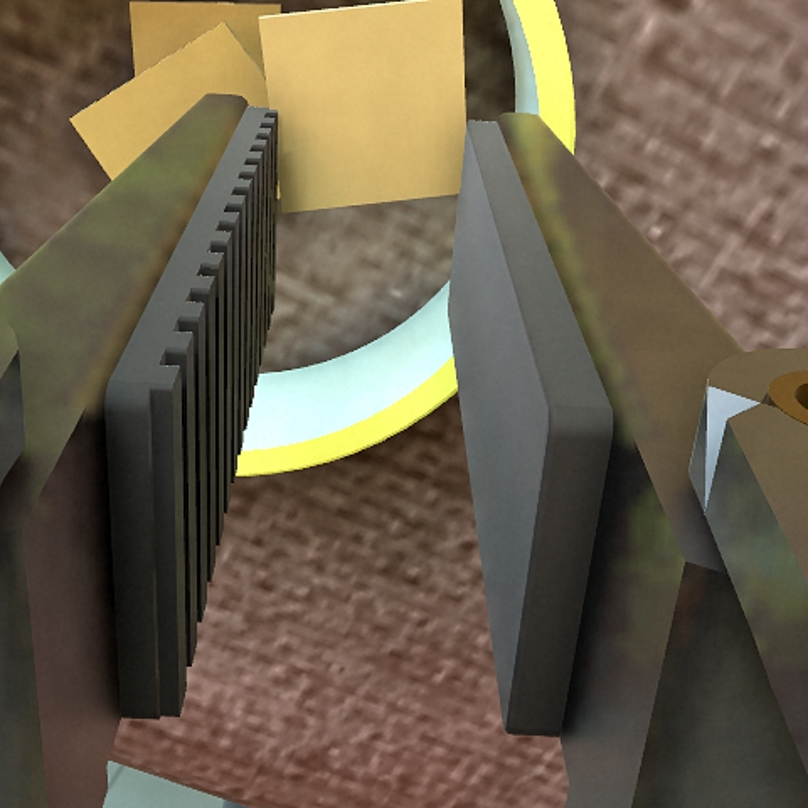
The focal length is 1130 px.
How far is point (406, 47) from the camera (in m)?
0.10
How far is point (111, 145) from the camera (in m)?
0.14
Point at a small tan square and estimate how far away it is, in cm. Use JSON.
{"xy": [335, 111], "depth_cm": 10.7}
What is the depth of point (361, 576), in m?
0.18
